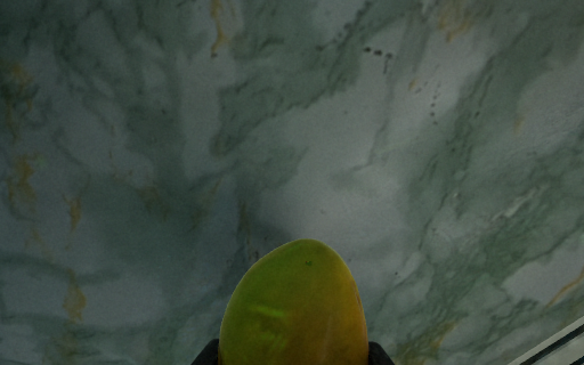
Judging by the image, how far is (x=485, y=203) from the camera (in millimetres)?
128

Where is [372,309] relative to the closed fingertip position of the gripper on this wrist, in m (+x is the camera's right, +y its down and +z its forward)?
(0.045, 0.016, 0.062)

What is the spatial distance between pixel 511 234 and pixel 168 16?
0.590 feet

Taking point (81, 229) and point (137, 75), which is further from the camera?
point (81, 229)

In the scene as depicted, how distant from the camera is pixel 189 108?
10.5 cm

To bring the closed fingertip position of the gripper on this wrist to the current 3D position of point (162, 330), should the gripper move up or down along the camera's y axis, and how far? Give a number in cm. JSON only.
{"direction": "down", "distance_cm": 2.7}

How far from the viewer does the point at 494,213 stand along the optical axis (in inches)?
5.16

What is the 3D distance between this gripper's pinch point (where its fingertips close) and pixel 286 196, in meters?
0.06

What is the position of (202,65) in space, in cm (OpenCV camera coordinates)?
(-3.3, -4.3, 10.0)

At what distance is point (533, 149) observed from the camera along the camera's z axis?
119 millimetres

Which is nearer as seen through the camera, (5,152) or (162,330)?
(5,152)

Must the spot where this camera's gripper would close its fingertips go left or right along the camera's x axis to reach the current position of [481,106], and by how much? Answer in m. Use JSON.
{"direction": "right", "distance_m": 0.077}

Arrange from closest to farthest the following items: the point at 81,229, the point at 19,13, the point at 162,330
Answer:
the point at 19,13 → the point at 81,229 → the point at 162,330

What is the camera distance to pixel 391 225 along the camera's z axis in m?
0.13

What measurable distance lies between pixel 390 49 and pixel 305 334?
9.9cm

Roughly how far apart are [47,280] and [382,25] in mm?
191

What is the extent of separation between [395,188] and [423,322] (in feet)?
0.30

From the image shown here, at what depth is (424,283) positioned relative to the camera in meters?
0.15

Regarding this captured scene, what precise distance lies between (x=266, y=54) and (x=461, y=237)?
0.414 ft

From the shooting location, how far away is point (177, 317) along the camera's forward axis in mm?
148

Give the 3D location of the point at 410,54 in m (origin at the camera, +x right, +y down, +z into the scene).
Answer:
(0.044, -0.048, 0.101)

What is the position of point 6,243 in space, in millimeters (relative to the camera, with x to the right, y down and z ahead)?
(-133, 28, 125)

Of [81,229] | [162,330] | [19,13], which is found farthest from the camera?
[162,330]

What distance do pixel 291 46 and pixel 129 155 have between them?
0.08 meters

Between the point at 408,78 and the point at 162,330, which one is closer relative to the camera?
the point at 408,78

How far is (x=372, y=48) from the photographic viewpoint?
0.328 ft

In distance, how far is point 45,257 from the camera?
0.13m
